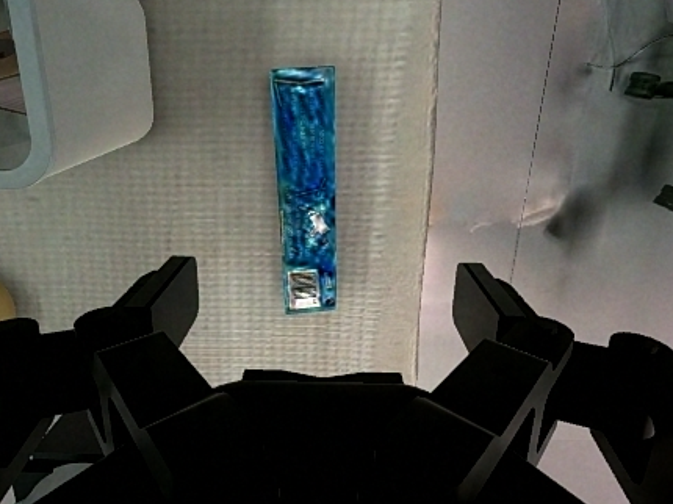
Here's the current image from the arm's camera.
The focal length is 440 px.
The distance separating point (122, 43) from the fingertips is 27.9 centimetres.
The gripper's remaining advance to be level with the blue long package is 21.7 centimetres.
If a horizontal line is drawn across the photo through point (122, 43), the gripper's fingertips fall below it.
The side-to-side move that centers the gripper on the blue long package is 2.2 centimetres to the left.
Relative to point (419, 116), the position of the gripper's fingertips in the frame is lower.
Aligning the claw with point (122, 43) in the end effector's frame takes 15.5 centimetres to the left and 9.3 centimetres up.
